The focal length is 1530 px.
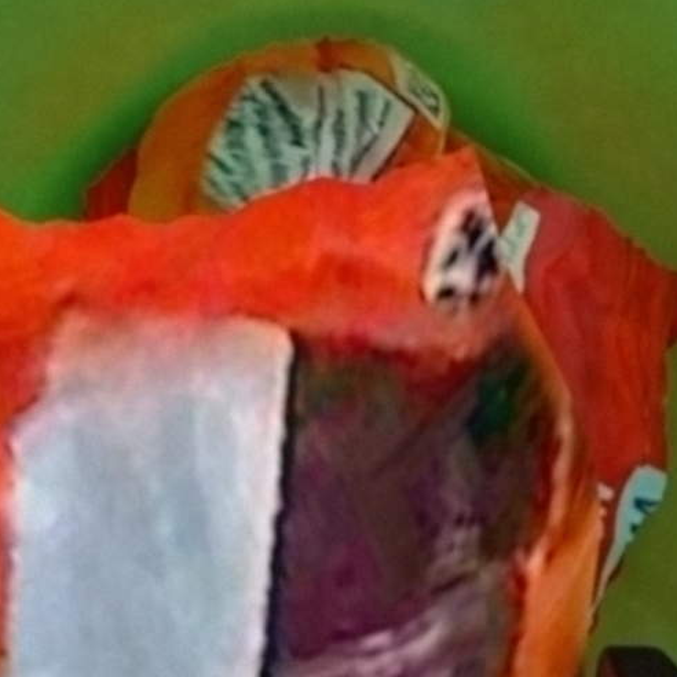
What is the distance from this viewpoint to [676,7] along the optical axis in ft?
0.571

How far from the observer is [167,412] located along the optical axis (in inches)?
3.81

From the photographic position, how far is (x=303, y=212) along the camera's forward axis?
103 mm

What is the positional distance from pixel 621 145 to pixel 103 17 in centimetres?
7.6

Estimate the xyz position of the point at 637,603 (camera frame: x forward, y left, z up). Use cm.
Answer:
(23.2, -4.4, -3.9)

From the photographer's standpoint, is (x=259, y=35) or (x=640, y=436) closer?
(x=640, y=436)

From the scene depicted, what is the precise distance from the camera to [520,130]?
246 millimetres

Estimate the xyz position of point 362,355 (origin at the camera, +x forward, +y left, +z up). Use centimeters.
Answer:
(9.9, -0.2, -0.1)

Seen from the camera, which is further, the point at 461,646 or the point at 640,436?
the point at 640,436

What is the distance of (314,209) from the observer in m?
0.103

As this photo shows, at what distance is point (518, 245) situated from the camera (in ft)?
0.644

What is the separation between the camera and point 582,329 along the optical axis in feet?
0.654

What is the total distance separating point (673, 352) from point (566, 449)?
13.5 centimetres

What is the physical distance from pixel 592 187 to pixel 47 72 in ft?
0.290

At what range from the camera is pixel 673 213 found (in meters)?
0.220

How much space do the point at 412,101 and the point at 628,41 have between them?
0.113 feet
